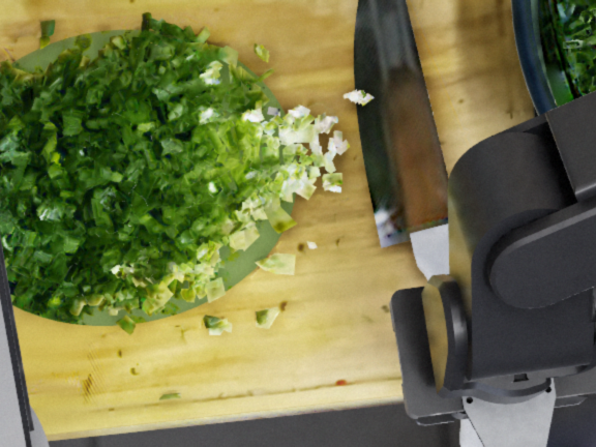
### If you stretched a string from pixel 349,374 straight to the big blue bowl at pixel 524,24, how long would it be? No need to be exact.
0.2 m

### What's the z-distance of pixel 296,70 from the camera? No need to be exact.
1.4 m

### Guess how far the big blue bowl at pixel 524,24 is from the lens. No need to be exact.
1.3 m

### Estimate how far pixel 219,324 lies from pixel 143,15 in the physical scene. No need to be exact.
0.2 m

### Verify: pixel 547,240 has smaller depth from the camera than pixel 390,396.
yes

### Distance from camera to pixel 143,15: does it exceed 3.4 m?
no

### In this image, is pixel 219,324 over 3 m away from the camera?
no

